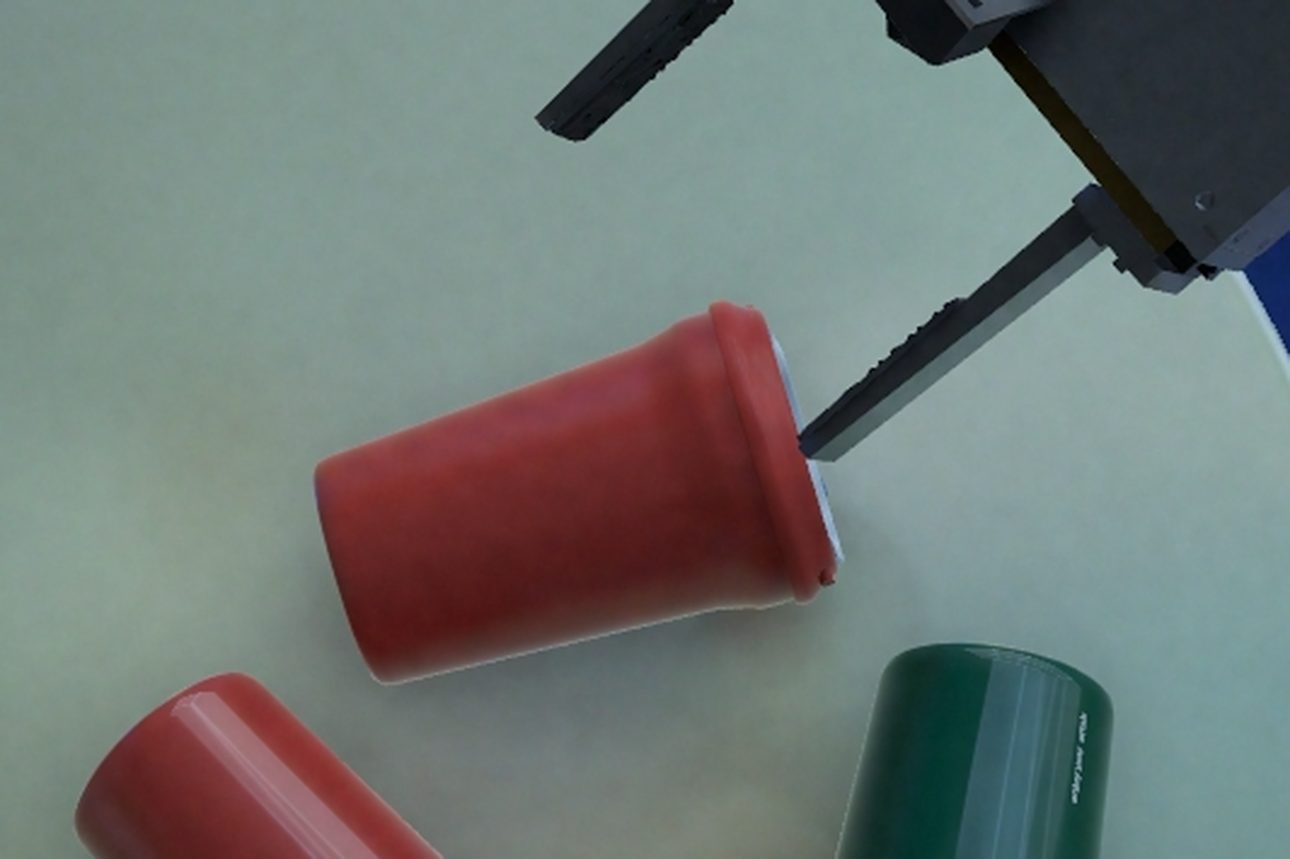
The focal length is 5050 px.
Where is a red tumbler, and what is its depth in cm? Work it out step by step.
Location: (439, 540)
Edge pixels: (334, 577), (749, 455)
Apparent size = sqrt((749 - 334)^2 + (577 - 455)^2) = 433 px
True size ≈ 12.0 cm
Distance = focal length * true size / apparent size = 5050 * 12.0 / 433 = 140.0 cm
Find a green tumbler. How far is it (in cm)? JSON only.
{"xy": [1010, 758], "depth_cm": 138.2}
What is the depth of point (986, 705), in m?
1.388
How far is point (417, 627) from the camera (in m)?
1.403
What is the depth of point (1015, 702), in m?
1.389
